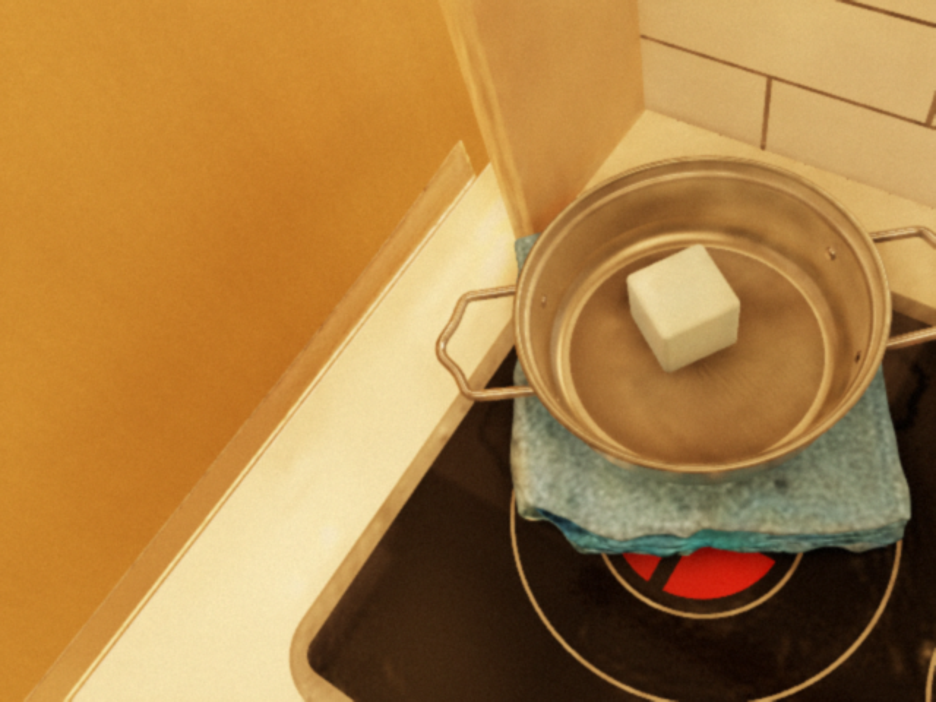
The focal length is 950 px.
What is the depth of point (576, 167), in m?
0.328
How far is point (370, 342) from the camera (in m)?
0.328
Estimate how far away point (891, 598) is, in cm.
25.2
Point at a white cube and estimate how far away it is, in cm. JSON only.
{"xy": [673, 304], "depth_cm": 26.8}
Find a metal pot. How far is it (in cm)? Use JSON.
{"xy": [793, 287], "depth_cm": 29.0}
